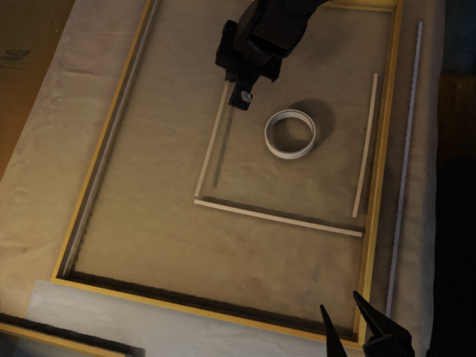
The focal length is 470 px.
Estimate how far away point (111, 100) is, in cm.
84.5
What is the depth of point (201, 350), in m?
0.668
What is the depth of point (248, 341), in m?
0.665
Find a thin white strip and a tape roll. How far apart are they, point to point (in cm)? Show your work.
Thin white strip: at (391, 277), depth ≈ 66.8 cm
Tape roll: at (309, 146), depth ≈ 73.6 cm
Difference in the image plane ≈ 21.9 cm
Depth difference = 73.6 - 66.8 = 6.8 cm
Distance = √(difference in the image plane² + depth difference²) = √(21.9² + 6.8²) = 22.9 cm
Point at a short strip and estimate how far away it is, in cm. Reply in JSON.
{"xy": [366, 148], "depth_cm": 73.5}
